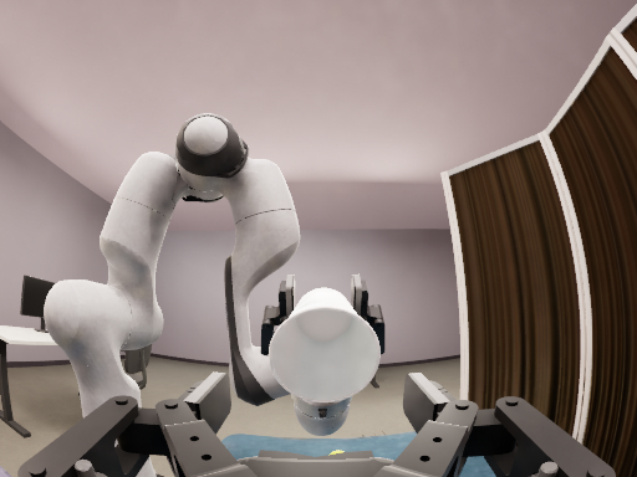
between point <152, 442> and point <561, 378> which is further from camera point <561, 378>
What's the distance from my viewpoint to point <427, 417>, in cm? approximately 8.7 cm
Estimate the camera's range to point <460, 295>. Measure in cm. approximately 108.2 cm
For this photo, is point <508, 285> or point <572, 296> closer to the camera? point <572, 296>
